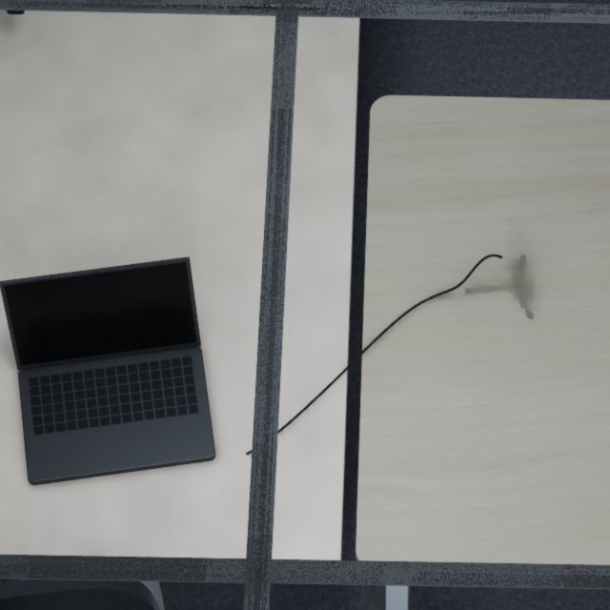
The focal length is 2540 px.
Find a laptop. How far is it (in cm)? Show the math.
Position in the image: (134, 337)
Edge pixels: (94, 268), (121, 473)
Apparent span = √((121 - 94)² + (473 - 268)²) = 207 px
Actual span ≈ 35.2 cm
Depth = focal length × actual span / apparent span = 2540 × 35.2 / 207 = 431.9 cm
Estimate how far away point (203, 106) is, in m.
4.702
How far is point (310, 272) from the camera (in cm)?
453.4
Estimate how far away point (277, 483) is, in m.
4.326
